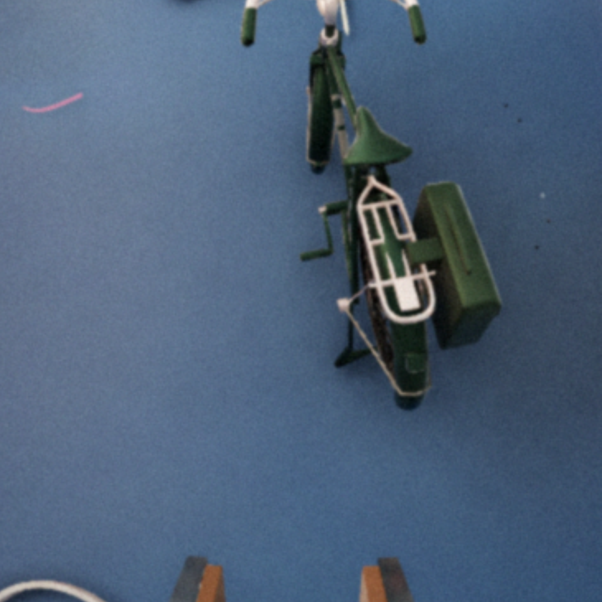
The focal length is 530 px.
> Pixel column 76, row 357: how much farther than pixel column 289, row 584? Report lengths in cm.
4.4
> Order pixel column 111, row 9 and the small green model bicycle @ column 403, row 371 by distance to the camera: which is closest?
small green model bicycle @ column 403, row 371
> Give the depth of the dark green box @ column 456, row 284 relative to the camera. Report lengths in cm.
13.5
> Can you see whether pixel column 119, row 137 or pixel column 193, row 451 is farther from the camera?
pixel column 119, row 137
